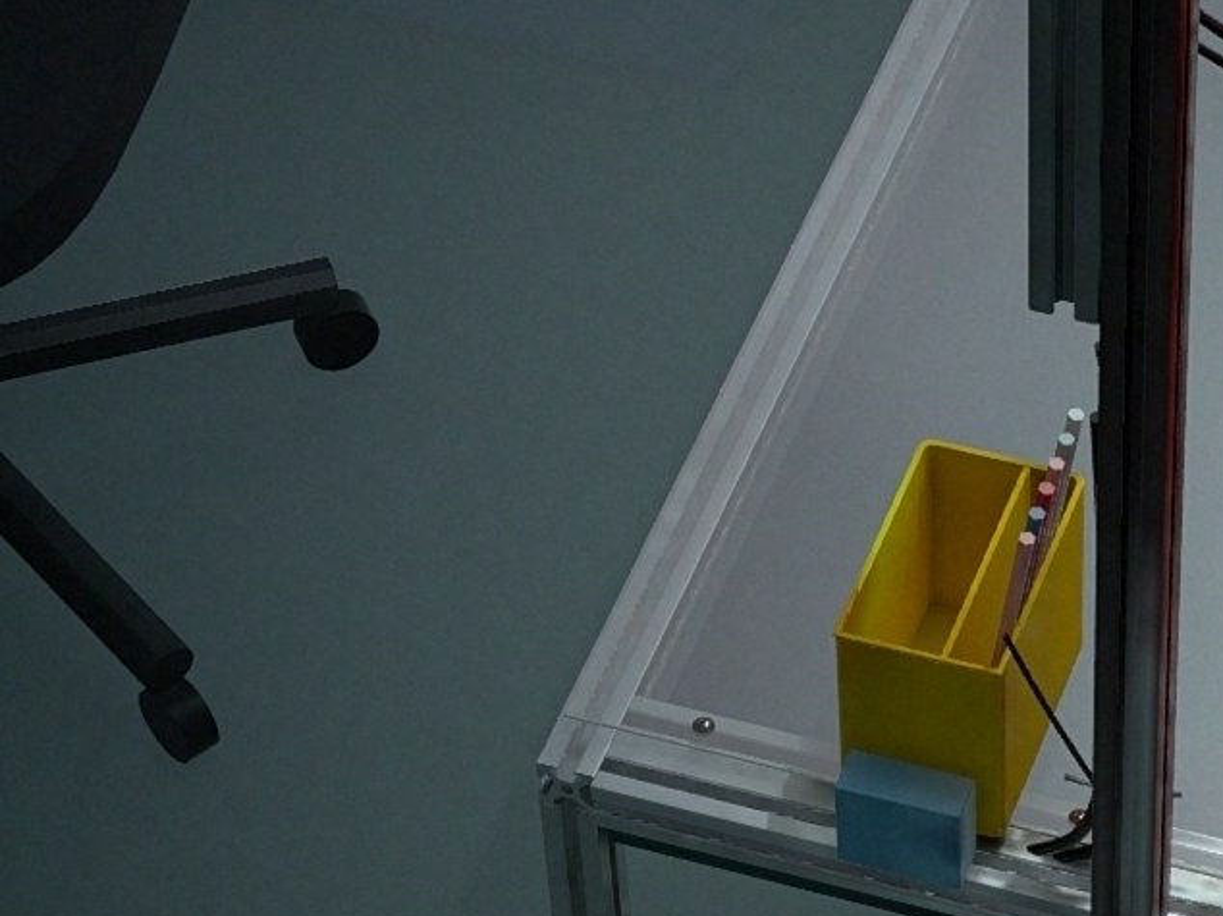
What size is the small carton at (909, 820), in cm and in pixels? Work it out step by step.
Actual size ≈ 6.8 cm
Edge pixels: (835, 802), (976, 837)
Size in pixels = √((976 − 835)² + (837 − 802)²) = 145 px
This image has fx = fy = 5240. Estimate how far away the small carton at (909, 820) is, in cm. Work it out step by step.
Depth = focal length × actual size ÷ size in pixels = 5240 × 6.8 ÷ 145 = 245.7 cm
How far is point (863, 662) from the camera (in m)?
2.354
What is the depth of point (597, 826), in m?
2.481
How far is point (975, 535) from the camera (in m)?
2.464
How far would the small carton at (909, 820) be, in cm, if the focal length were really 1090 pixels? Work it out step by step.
Depth = focal length × actual size ÷ size in pixels = 1090 × 6.8 ÷ 145 = 51.1 cm
